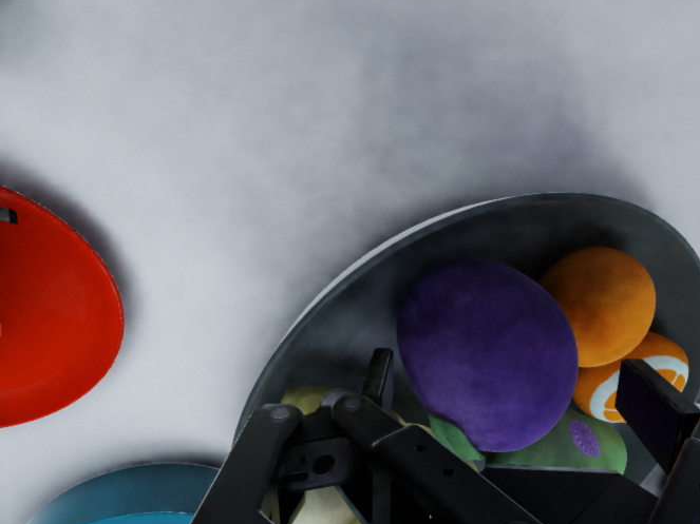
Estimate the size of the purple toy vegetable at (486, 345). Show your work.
Real span ≈ 7.6 cm
Edge pixels: (447, 261), (531, 443)
Span in pixels = √((531 - 447)² + (443 - 261)²) = 200 px
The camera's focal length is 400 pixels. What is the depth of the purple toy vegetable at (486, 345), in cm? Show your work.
Distance from the camera = focal length · real span / span in pixels = 400 · 7.6 / 200 = 15.2 cm
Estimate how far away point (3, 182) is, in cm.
12.6
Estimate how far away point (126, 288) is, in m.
0.149
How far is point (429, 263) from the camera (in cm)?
17.7
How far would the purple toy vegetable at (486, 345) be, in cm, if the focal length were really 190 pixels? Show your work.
Distance from the camera = focal length · real span / span in pixels = 190 · 7.6 / 200 = 7.2 cm
